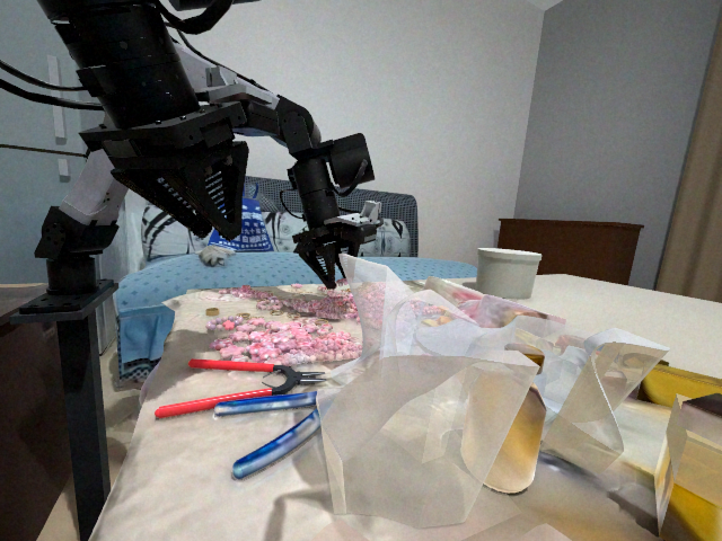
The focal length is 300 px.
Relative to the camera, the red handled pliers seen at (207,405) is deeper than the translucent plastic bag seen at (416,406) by 10.8 cm.
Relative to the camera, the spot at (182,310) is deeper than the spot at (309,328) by 6.7 cm.
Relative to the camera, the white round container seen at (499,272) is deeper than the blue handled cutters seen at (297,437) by 53.5 cm.
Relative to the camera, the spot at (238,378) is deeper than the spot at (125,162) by 10.7 cm.
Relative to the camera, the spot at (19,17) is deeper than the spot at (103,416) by 45.5 cm.
